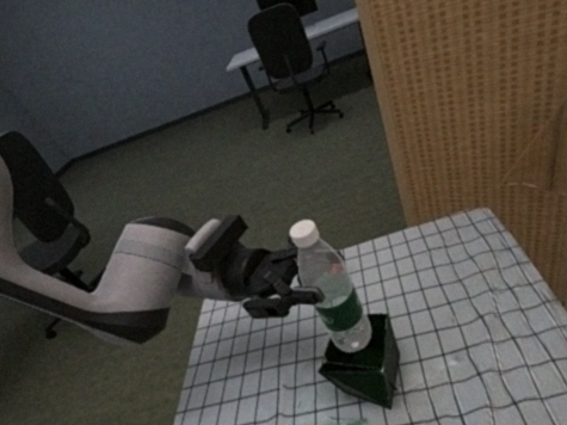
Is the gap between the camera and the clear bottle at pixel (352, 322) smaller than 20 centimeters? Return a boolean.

false

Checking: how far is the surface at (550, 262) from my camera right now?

96.0 centimeters

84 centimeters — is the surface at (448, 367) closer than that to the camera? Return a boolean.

true

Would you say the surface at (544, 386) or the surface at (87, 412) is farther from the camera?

the surface at (87, 412)

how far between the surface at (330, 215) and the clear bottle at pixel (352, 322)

181.8 centimeters

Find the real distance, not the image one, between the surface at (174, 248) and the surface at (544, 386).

57.8 centimeters

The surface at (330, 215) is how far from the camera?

224.0 centimeters

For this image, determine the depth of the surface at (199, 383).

70.8 centimeters

